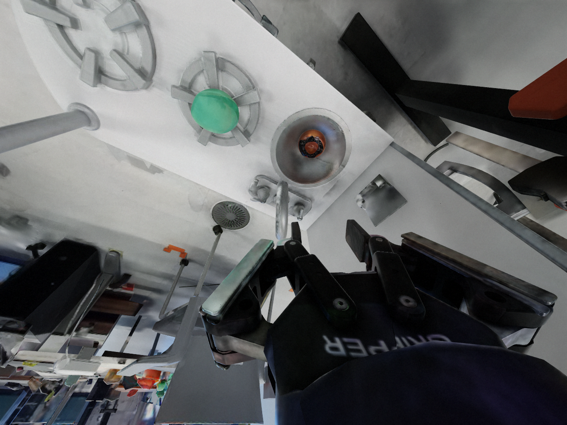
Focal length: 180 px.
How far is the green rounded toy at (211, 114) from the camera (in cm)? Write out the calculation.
True size ~ 6.2 cm
Opposite edges: (200, 126), (230, 96)
Size in the image = sqrt((230 - 200)**2 + (126 - 96)**2) = 42 px
Distance = focal length * true size / size in the image = 180 * 6.2 / 42 = 26.6 cm
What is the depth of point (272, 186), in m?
0.396
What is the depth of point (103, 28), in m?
0.242
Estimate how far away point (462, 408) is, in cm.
2.6
